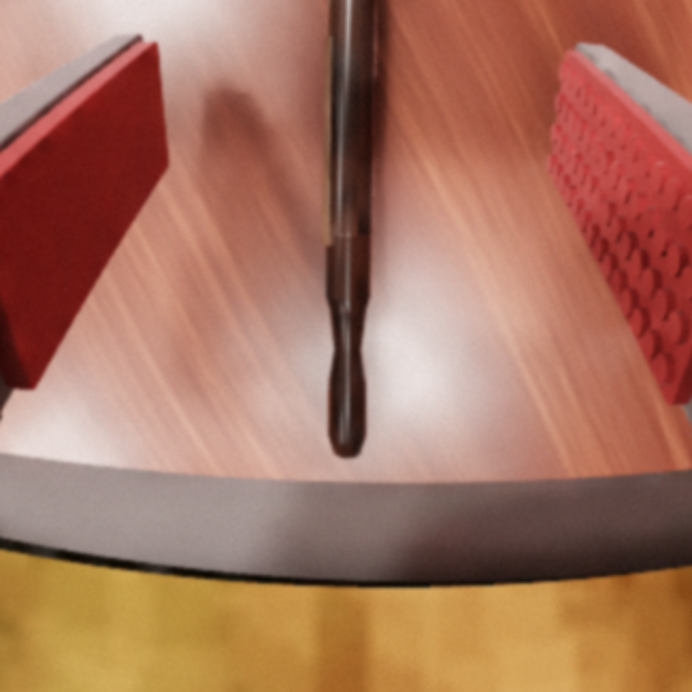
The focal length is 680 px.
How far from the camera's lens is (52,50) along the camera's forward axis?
11.9 cm

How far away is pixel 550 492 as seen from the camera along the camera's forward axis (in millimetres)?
27

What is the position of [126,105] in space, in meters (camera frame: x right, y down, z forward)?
(-0.030, -0.031, 0.084)

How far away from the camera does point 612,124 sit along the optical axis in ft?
0.238

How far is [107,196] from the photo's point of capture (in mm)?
80

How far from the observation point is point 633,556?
0.084ft

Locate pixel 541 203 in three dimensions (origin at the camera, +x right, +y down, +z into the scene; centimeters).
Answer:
(3.8, -2.7, 12.7)

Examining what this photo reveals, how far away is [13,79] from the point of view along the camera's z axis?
0.398ft

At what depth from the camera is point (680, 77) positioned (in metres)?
0.117

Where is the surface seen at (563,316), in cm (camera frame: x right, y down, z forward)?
(4.4, -0.5, 13.4)

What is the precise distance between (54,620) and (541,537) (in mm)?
19

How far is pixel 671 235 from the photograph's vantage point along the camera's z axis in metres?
0.060

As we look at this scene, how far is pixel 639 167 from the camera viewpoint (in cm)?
6.5

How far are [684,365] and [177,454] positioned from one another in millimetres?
114

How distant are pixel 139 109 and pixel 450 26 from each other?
0.062 m

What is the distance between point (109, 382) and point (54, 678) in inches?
5.05

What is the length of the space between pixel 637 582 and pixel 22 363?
5.7cm
